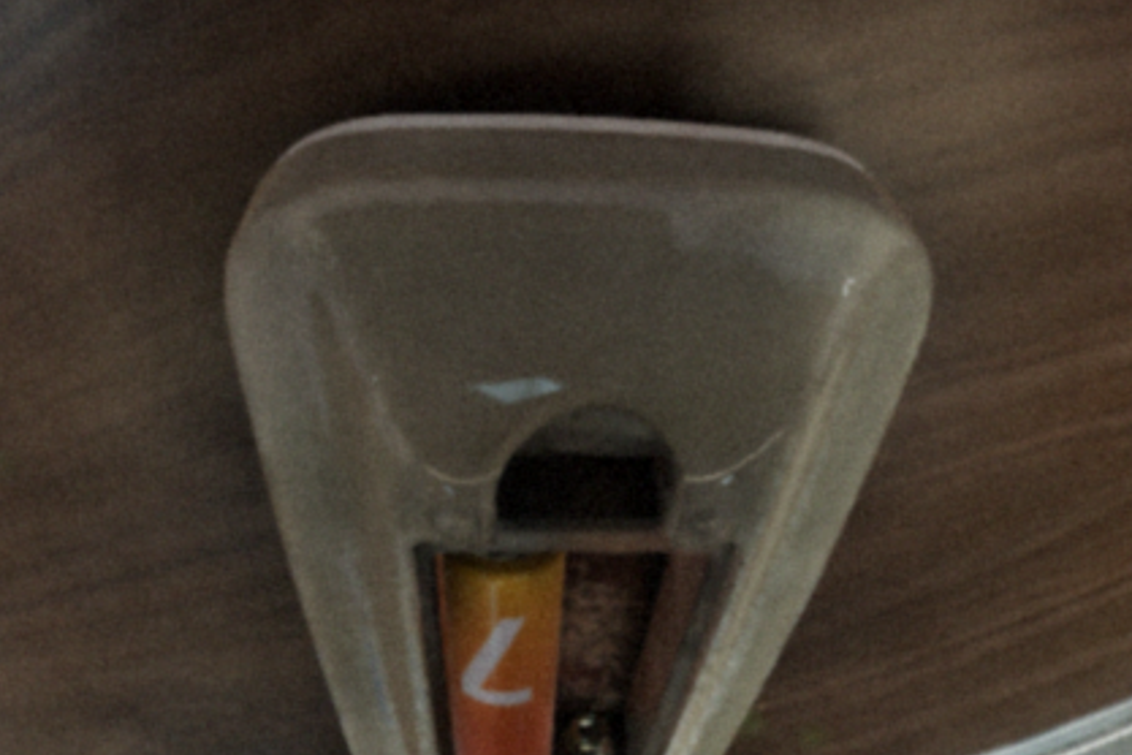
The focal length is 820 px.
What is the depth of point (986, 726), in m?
0.136
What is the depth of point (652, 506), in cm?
5.9
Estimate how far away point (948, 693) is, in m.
0.124
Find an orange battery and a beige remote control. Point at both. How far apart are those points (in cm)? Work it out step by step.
Orange battery: at (511, 634), depth ≈ 6.5 cm
Beige remote control: at (517, 335), depth ≈ 4.7 cm
Offset in the image plane ≈ 2.2 cm
Depth offset = 6.5 - 4.7 = 1.8 cm
Straight-line distance = sqrt(offset in the image plane^2 + depth offset^2) = sqrt(2.2^2 + 1.8^2) = 2.8 cm
